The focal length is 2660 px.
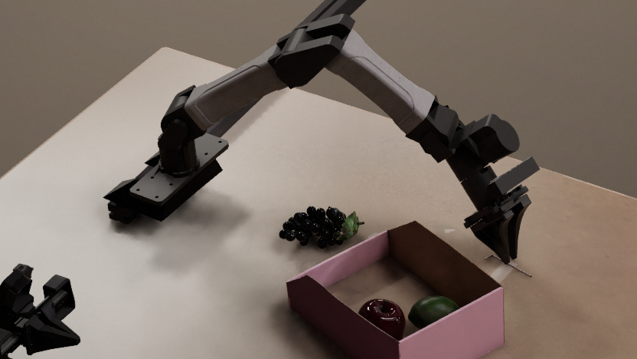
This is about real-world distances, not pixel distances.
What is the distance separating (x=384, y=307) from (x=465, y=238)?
30.6cm

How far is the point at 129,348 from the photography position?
428.9cm

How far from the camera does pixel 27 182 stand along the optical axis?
15.339 ft

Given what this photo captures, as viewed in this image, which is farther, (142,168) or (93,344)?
(142,168)

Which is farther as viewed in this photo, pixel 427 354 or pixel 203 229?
pixel 203 229

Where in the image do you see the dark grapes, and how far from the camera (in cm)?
(301, 229), 445.4 cm

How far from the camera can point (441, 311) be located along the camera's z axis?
166.35 inches

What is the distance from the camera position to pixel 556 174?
458.2cm

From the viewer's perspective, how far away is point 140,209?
4522 millimetres

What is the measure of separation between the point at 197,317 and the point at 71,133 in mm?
595

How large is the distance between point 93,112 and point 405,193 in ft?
2.088

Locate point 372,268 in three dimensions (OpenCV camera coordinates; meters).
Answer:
(0.089, 0.148, 4.402)

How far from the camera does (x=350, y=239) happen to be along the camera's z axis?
4.477 m

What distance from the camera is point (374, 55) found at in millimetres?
4290

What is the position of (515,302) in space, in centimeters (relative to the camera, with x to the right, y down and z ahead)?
(32.0, 19.9, 431.2)

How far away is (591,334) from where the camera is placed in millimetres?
4234

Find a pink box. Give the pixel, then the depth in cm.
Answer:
(399,279), 437.5 cm

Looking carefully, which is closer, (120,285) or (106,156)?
(120,285)

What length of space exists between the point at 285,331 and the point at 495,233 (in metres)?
0.383
